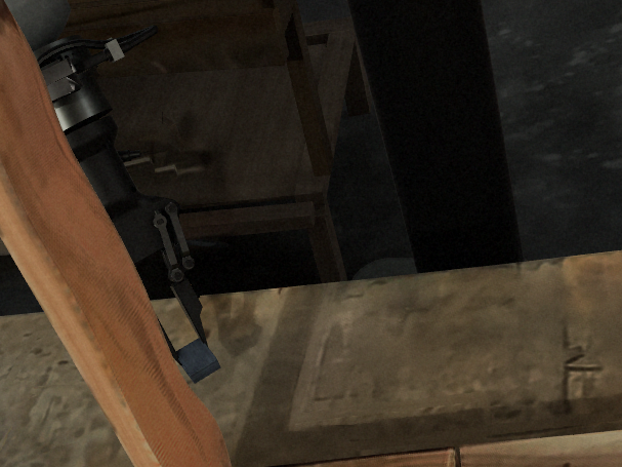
1. How far away from the viewer does point (445, 157) sit?
[A] 109.2 centimetres
[B] 194.6 centimetres
[A] 109.2 centimetres
2. From where this photo was taken, how far away is point (483, 141)?
[A] 74.7 centimetres
[B] 109.6 centimetres
[B] 109.6 centimetres
3. Depth-wise, point (395, 232) or point (27, 338): which comes first?
[A] point (395, 232)
[B] point (27, 338)
[B] point (27, 338)
